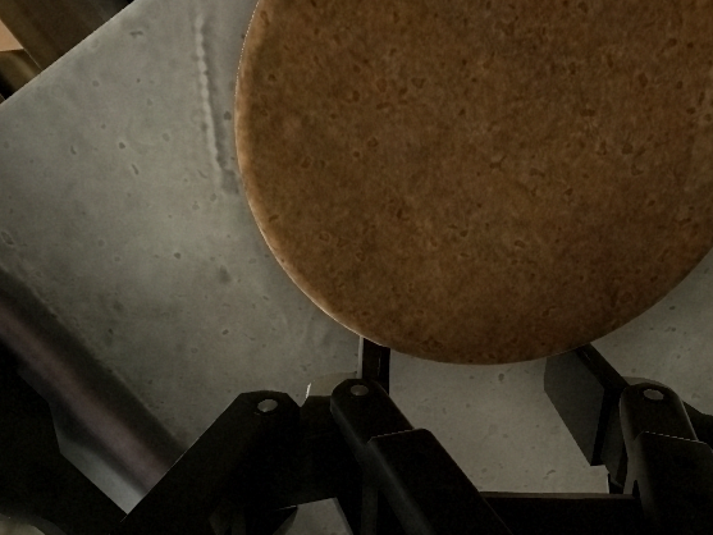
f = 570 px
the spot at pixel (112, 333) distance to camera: 17.7 cm.
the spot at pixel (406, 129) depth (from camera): 12.0 cm.
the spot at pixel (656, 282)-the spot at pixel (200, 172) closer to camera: The spot at pixel (656, 282).
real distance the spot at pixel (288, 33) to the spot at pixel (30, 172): 8.9 cm.
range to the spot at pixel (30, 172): 15.6 cm.
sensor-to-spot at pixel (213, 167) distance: 15.5 cm.
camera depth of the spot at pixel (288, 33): 11.3 cm.
